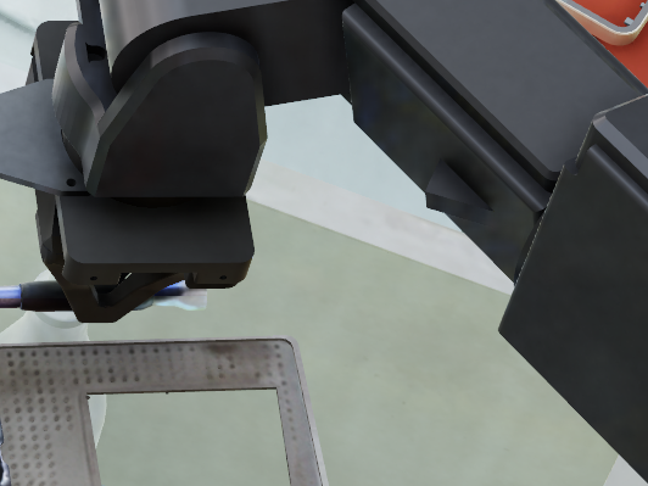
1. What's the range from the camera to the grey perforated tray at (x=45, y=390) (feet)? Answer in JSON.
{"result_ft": 5.6}
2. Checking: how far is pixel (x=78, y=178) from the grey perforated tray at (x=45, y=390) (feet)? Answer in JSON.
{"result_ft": 0.4}
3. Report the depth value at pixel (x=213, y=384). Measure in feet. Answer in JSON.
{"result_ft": 5.7}
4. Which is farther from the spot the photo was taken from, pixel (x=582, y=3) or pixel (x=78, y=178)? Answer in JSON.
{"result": "pixel (x=582, y=3)"}
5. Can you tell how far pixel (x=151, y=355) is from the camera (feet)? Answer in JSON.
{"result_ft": 5.7}
